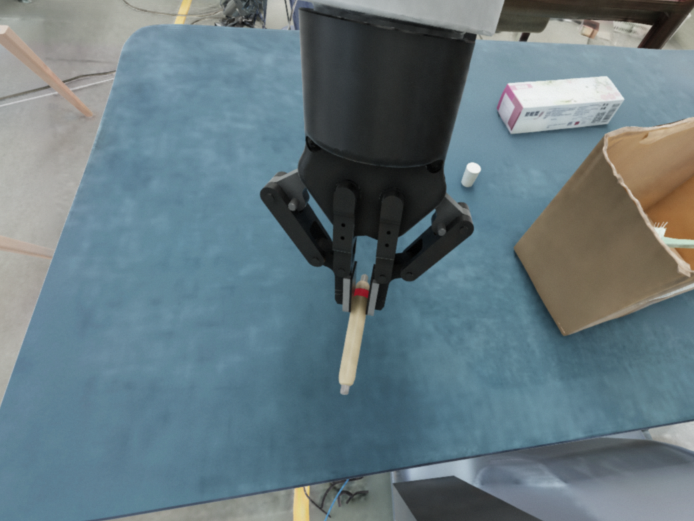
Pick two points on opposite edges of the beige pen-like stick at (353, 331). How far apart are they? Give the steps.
Actual size: about 9.8 cm
Edge pixels: (343, 394), (364, 273)
Size in the image = sqrt((364 - 343)^2 + (394 - 273)^2) = 123 px
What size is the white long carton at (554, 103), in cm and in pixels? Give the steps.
Actual size: about 20.2 cm
Edge pixels: (497, 109), (623, 98)
Size in the image = sqrt((623 - 497)^2 + (109 - 98)^2) = 126 px
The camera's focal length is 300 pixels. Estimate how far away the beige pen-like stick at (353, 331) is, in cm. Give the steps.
Distance = focal length * actual size / size in the image = 300 * 9.8 / 123 = 23.9 cm
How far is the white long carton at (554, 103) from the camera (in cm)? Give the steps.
Distance = focal length * actual size / size in the image = 300 * 20.2 / 126 = 48.1 cm
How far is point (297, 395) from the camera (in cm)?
29.3
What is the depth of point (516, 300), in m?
0.361
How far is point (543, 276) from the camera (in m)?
0.349
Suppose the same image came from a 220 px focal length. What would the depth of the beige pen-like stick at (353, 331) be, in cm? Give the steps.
Distance = focal length * actual size / size in the image = 220 * 9.8 / 123 = 17.5 cm
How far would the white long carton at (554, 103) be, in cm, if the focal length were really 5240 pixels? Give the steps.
Distance = focal length * actual size / size in the image = 5240 * 20.2 / 126 = 840.1 cm
